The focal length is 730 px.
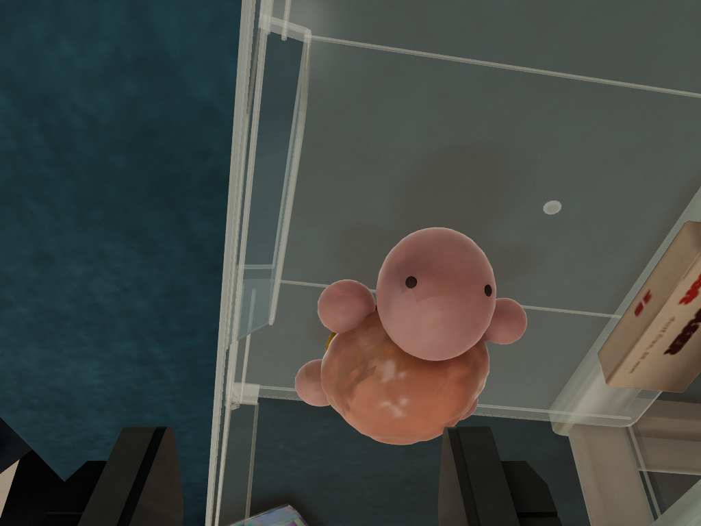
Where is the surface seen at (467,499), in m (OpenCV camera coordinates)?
(0.016, 0.032, 0.097)

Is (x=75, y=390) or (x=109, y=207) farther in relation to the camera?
(x=75, y=390)

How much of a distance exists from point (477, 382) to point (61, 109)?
127mm

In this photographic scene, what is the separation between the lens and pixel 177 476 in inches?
4.63

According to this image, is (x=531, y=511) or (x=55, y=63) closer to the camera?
(x=531, y=511)

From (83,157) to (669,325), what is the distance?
6.29 inches

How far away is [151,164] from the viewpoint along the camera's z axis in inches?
7.20

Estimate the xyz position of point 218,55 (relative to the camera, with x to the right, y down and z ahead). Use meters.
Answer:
(-0.029, -0.046, 0.161)

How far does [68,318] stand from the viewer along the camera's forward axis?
0.226 meters

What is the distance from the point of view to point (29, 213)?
0.637ft

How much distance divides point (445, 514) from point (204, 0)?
0.111 m

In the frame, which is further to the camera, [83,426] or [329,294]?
[83,426]

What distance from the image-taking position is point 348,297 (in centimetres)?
19.2

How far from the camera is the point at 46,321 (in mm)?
227

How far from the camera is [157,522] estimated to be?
4.19 inches

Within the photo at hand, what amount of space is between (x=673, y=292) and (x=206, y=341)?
0.457 ft

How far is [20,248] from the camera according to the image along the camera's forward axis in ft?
0.668
